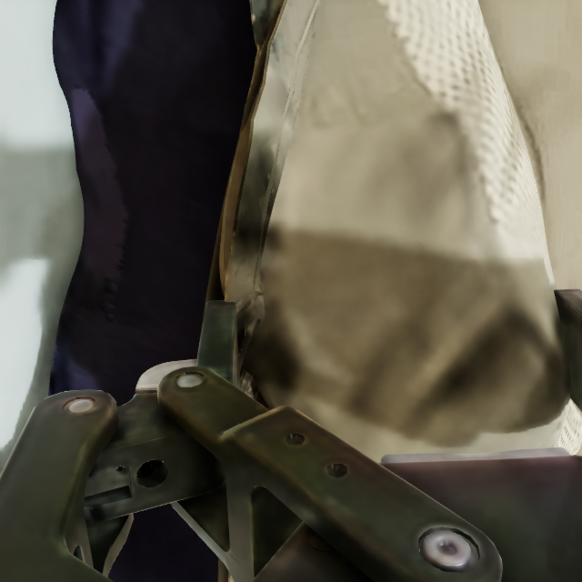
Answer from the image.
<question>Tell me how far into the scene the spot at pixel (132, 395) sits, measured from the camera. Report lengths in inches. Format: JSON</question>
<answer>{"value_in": 8.8}</answer>
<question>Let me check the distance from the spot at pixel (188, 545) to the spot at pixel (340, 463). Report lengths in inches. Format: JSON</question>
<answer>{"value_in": 6.9}</answer>
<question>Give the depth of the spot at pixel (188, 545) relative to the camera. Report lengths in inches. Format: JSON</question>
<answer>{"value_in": 9.3}</answer>
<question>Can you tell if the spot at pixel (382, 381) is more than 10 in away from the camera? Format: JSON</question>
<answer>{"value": false}</answer>
